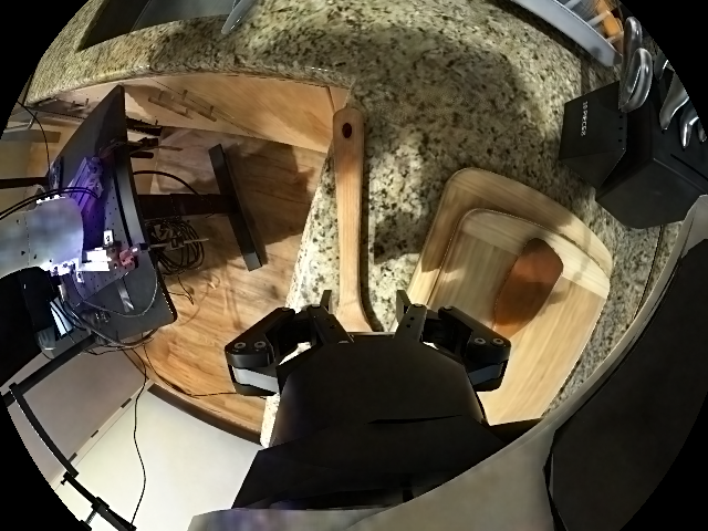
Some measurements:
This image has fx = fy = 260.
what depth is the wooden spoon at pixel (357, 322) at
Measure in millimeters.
About 279 millimeters

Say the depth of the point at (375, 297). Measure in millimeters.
About 290 millimeters

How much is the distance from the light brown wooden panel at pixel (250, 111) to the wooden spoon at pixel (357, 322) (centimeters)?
About 59.2 centimeters

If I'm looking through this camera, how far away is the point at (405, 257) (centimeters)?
About 27.9 centimeters

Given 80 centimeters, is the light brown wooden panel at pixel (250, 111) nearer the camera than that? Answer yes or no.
Yes

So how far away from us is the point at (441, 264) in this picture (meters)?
About 0.262 meters

